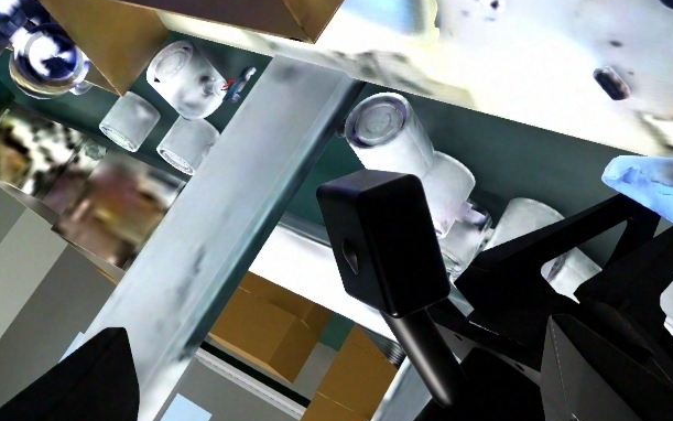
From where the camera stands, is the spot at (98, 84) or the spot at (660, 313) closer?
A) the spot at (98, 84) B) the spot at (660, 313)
B)
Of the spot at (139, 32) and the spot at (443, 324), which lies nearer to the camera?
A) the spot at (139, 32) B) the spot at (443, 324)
B)
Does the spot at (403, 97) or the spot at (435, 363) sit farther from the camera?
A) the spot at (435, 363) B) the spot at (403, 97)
B)
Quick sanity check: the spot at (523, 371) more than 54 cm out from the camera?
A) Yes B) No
B)
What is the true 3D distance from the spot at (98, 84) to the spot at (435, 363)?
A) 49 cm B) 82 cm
A)
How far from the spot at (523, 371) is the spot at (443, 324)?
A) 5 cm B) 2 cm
A)
